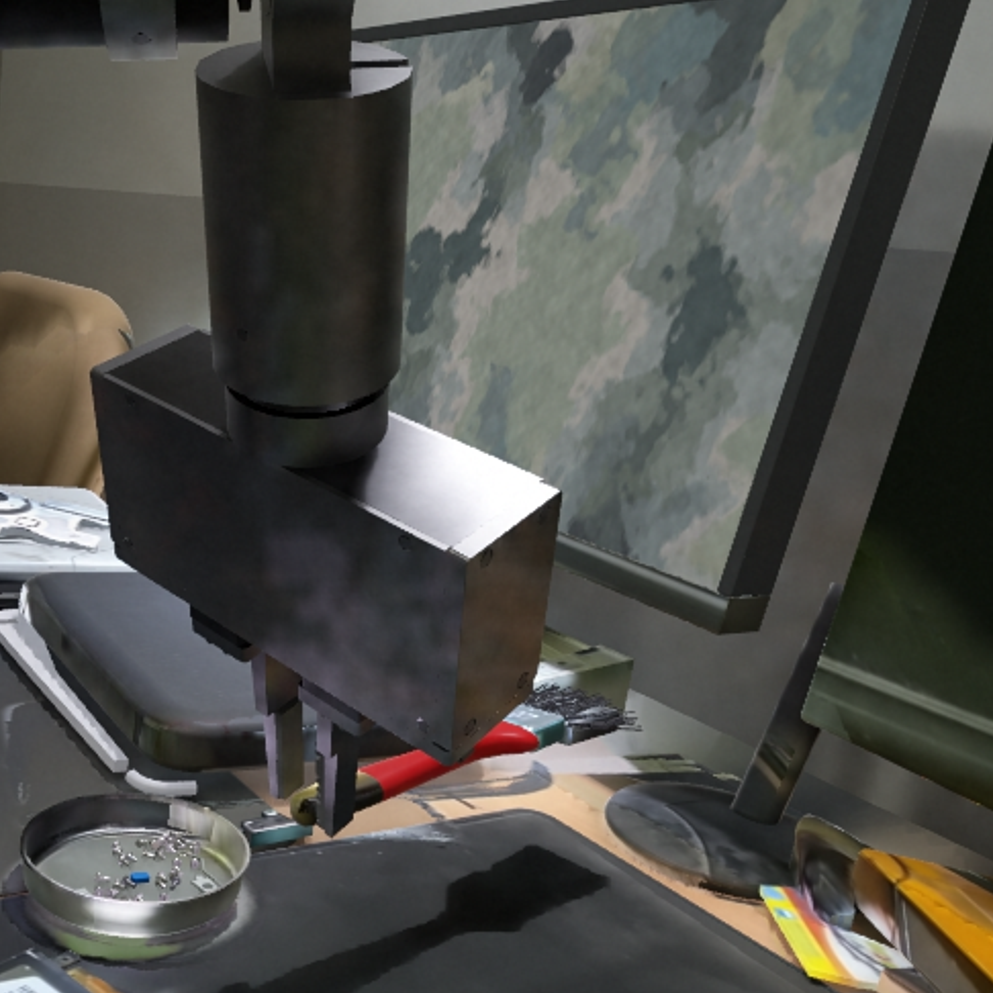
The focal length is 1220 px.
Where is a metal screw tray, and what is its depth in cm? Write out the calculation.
Position in the image: (60, 842)
Edge pixels: (22, 865), (249, 865)
Span in pixels = 249 - 22 = 227 px
Actual span ≈ 9.1 cm
Depth = focal length · actual span / span in pixels = 1220 · 9.1 / 227 = 48.9 cm
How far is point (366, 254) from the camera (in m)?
0.297
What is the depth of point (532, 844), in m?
0.572
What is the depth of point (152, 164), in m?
1.392
